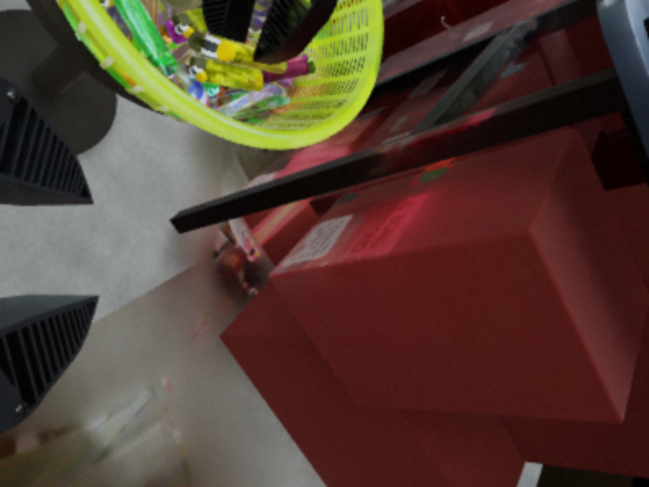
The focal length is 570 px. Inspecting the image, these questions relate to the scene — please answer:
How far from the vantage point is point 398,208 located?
0.64 m

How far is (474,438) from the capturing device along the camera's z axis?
3.019 ft

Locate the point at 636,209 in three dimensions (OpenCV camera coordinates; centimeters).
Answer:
(43.5, -4.7, 80.1)

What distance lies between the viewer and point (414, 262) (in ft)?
1.76

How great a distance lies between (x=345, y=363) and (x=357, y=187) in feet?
0.78

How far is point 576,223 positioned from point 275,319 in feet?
1.71

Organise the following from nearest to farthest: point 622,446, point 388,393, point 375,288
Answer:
point 375,288
point 388,393
point 622,446

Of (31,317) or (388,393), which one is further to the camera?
(388,393)

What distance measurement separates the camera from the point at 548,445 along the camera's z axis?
0.95 metres

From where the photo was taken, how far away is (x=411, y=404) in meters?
0.68

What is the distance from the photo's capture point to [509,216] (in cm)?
48.6

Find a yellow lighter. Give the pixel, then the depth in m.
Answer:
(205,40), 0.286 m

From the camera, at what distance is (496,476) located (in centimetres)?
94.3

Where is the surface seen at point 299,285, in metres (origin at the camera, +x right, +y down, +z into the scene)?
(-0.028, 0.048, 0.653)

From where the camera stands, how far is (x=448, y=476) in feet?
2.81

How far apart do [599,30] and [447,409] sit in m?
0.65

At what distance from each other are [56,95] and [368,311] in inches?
21.90
